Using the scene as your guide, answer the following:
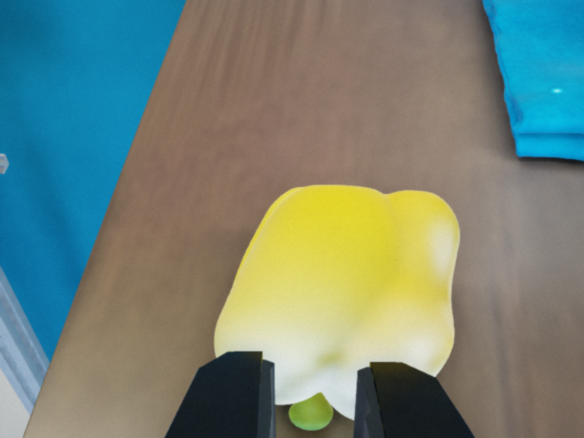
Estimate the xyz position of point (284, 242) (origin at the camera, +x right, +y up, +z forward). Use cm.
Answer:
(-0.2, -0.5, 13.0)

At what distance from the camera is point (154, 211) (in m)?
0.20

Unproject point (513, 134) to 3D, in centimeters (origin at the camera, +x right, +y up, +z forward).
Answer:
(7.0, 2.7, 21.5)

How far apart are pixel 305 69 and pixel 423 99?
43mm

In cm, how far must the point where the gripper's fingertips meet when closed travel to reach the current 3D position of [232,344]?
1.8

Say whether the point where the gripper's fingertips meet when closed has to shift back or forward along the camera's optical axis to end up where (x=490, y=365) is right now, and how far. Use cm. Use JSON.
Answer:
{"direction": "forward", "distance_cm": 3.7}

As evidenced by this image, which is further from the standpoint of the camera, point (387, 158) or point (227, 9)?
point (227, 9)

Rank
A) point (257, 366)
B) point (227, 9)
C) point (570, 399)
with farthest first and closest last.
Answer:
point (227, 9) > point (570, 399) > point (257, 366)

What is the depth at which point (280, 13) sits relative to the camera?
0.872ft

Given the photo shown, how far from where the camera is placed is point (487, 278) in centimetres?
18.1

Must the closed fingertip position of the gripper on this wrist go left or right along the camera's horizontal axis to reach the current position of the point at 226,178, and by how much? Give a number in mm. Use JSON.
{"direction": "left", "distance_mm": 24}

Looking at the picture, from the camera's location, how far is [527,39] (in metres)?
0.24

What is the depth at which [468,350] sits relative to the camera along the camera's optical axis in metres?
0.17

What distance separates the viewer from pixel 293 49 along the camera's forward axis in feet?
0.82

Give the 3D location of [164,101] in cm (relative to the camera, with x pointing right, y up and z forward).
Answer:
(-4.3, 4.0, 22.9)

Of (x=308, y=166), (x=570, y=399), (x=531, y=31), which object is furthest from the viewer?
(x=531, y=31)

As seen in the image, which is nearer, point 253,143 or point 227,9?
point 253,143

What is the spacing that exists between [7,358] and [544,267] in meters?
0.36

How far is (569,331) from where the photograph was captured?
170mm

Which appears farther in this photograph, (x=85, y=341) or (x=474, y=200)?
(x=474, y=200)

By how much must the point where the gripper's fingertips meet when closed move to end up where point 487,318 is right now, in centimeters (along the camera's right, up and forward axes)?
(4.6, 0.8, 4.6)

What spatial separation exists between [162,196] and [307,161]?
0.149 feet

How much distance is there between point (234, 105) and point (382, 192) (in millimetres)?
61

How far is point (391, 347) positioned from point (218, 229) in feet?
0.27

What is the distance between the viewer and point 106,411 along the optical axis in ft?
0.51

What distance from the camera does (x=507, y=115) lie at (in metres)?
0.23
